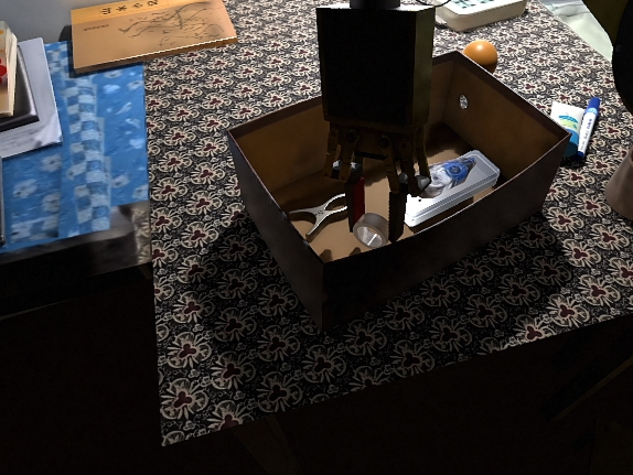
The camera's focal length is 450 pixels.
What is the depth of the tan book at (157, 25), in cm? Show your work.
True size ≈ 24.8 cm
Edge pixels: (72, 42), (226, 13)
Size in the image = sqrt((226 - 72)^2 + (42 - 13)^2) = 157 px
Depth = focal length * true size / size in the image = 450 * 24.8 / 157 = 71.1 cm
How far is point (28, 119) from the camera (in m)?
0.63
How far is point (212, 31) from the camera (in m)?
0.75
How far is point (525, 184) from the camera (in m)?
0.47
